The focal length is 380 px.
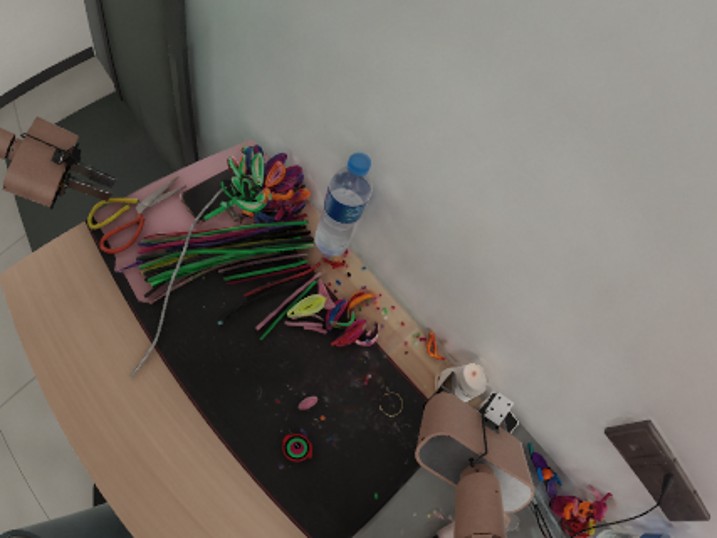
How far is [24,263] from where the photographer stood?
52.1 centimetres

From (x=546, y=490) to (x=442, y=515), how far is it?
0.693 ft

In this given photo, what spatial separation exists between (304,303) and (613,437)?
0.521 meters

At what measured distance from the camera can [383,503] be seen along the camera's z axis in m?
0.505

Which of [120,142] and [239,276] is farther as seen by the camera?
[120,142]

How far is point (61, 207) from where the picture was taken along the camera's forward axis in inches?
51.50

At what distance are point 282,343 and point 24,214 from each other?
1.569 metres

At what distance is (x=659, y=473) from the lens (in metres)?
0.376

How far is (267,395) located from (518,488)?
37.2 centimetres

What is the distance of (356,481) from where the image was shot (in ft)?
1.693

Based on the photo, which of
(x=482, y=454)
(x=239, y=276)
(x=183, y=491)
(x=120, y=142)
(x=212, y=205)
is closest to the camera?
(x=482, y=454)

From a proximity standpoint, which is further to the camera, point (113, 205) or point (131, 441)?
point (113, 205)

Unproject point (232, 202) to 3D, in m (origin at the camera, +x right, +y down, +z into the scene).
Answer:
(-0.212, -0.113, 0.618)

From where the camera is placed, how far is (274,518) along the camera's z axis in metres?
0.467

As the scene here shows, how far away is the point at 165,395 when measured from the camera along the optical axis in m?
0.507

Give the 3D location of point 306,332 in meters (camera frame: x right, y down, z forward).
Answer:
(-0.083, 0.100, 0.603)

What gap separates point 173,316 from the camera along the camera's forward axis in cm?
55.9
